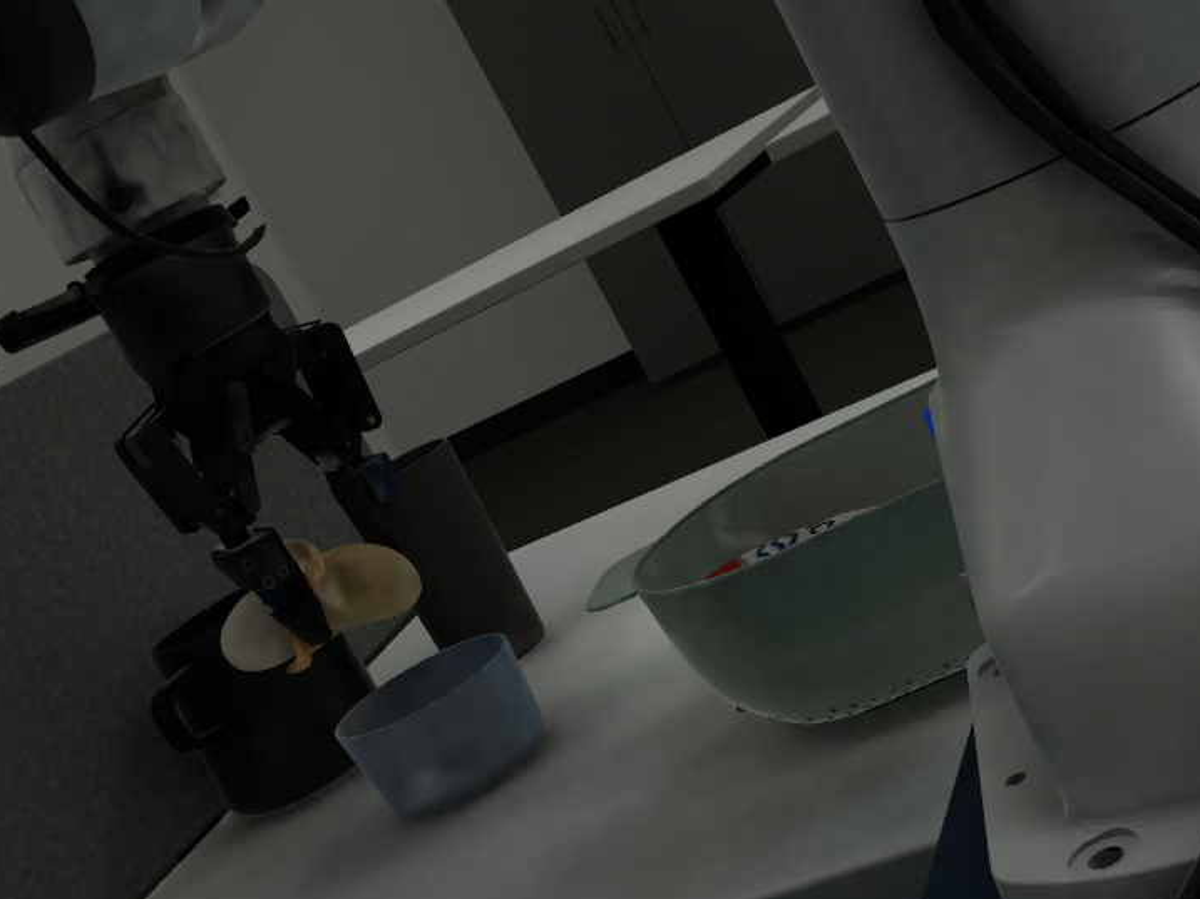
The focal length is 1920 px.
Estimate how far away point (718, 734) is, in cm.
94.7
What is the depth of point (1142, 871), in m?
0.405
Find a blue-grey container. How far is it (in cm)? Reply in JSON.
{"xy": [467, 717], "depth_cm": 104.4}
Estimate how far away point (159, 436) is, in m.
0.894
